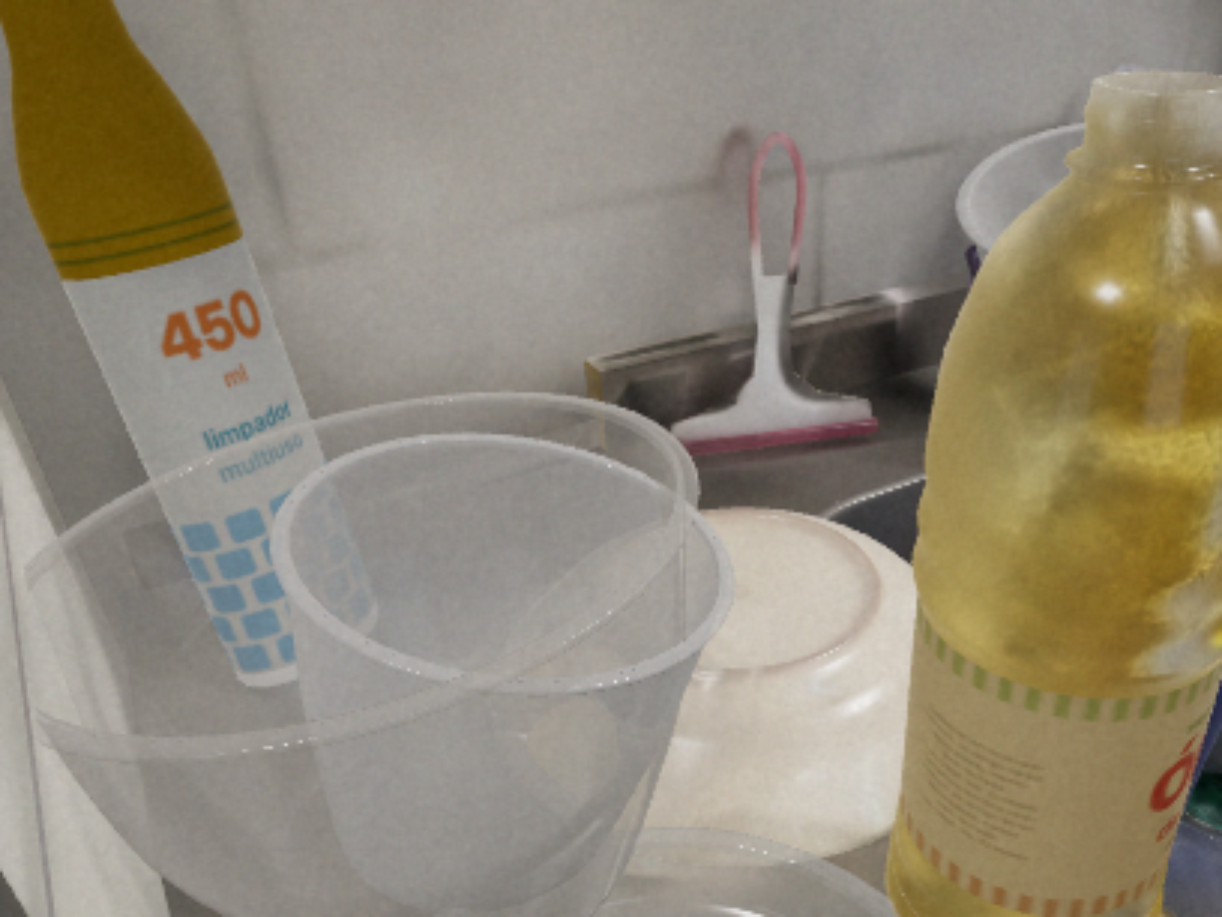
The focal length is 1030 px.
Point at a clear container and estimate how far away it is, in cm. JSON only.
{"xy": [160, 594], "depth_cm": 33.6}
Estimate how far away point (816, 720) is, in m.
0.354
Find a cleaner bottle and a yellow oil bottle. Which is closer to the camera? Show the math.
Cleaner bottle: pixel (118, 250), depth: about 34.2 cm
Yellow oil bottle: pixel (1124, 430), depth: about 18.9 cm
Depths: 18.9 < 34.2
Closer: yellow oil bottle
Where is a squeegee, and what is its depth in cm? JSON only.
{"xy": [789, 397], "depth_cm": 57.3}
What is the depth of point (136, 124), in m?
0.339
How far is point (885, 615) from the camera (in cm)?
39.1
